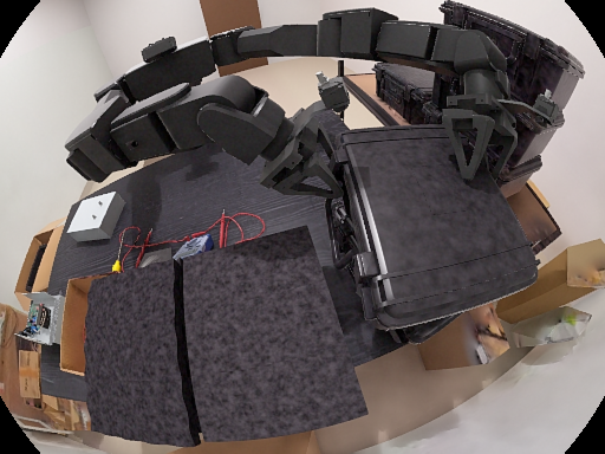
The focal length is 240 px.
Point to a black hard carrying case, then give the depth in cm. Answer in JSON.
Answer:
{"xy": [449, 253], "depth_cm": 19.8}

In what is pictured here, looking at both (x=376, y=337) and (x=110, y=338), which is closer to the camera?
(x=110, y=338)

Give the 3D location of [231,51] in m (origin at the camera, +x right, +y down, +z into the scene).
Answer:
(-0.204, -0.501, 0.532)

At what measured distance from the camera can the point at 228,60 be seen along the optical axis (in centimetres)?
55.4

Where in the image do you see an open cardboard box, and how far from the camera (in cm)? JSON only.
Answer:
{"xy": [44, 274], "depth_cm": 52.2}

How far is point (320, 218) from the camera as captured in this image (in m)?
0.540

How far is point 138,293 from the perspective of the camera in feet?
0.905

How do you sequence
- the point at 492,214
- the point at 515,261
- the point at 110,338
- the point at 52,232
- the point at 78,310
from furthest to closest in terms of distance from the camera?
1. the point at 52,232
2. the point at 78,310
3. the point at 110,338
4. the point at 492,214
5. the point at 515,261

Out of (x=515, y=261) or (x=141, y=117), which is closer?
(x=515, y=261)

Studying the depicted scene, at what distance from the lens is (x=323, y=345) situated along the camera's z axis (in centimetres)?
23.7

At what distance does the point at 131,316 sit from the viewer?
257mm

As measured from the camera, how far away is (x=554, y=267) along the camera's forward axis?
21.64 inches

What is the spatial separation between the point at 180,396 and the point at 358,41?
23.33 inches

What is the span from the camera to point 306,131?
0.261 m

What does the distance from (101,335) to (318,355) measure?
31.7 centimetres

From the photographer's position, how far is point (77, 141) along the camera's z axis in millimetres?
238

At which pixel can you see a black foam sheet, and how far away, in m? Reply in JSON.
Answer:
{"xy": [271, 339], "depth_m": 0.245}

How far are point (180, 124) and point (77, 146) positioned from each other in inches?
8.79

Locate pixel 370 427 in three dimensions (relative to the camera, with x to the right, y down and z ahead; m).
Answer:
(0.314, 0.925, 0.798)

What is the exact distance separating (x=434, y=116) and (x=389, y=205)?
355 mm
